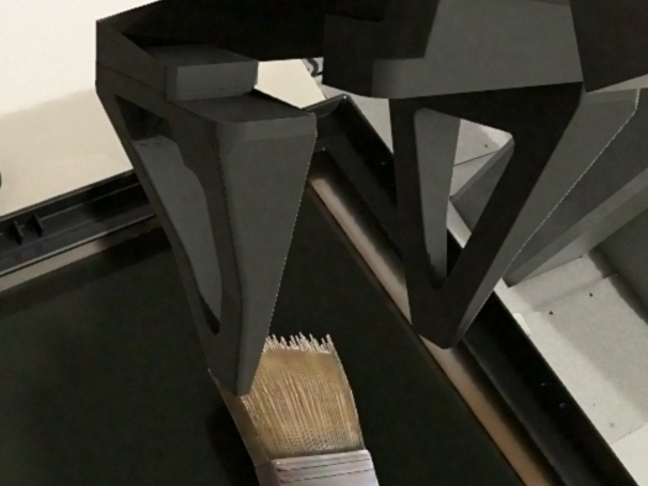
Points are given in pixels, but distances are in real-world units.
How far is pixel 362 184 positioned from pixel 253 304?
15.6 cm

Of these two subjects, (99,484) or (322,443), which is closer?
(99,484)

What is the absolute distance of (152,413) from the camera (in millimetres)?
281

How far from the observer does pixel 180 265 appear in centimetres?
22.5

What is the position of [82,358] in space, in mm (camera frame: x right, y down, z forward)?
(-73, 35, 280)

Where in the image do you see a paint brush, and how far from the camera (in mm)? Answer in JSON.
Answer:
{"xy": [291, 391], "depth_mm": 289}

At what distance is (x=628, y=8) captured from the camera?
134 mm

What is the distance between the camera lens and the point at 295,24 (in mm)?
222

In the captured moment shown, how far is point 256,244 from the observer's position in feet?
0.616

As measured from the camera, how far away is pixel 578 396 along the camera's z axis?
1056 millimetres

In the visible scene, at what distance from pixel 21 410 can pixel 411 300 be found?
114 millimetres

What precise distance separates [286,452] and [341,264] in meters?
0.082

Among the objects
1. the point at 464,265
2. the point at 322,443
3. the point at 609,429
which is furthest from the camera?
the point at 609,429

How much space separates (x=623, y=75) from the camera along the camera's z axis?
136mm

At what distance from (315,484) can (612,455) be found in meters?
0.106

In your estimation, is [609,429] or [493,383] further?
[609,429]

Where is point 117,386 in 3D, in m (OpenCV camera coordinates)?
(-0.062, 0.044, 0.281)

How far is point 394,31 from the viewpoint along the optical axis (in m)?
0.183
